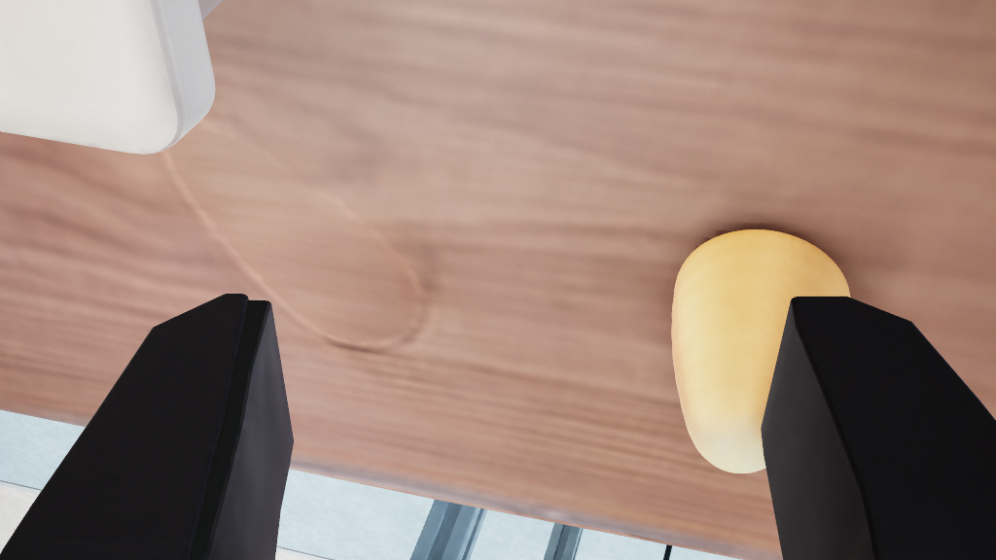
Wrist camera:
How far away is pixel column 38, row 390 from the hand's fingertips (centimeters)?
25.0

how far in front of the tool tip is pixel column 336, row 82, along the approach
I need it in centimeters.
11.1

Question for the scene: gripper goes 26 cm ahead in its facing direction — is pixel column 358, row 53 still beyond it? Answer yes or no.
no

How far to the side of the end effector does pixel column 336, row 82 lie (centimeters)?
3.5 left

Which direction, left or right, aligns the end effector with pixel column 358, row 53?
left

